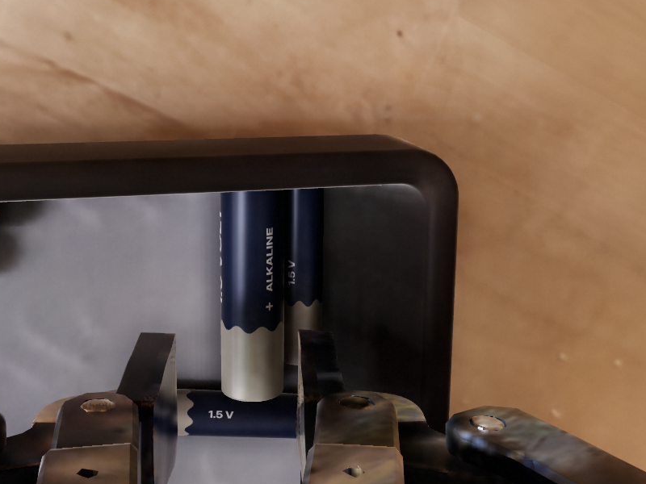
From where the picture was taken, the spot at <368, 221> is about 0.19 metres away.
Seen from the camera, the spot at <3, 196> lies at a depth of 0.15 metres.
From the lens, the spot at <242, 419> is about 0.21 metres away.
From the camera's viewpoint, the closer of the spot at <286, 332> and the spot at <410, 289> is the spot at <410, 289>.
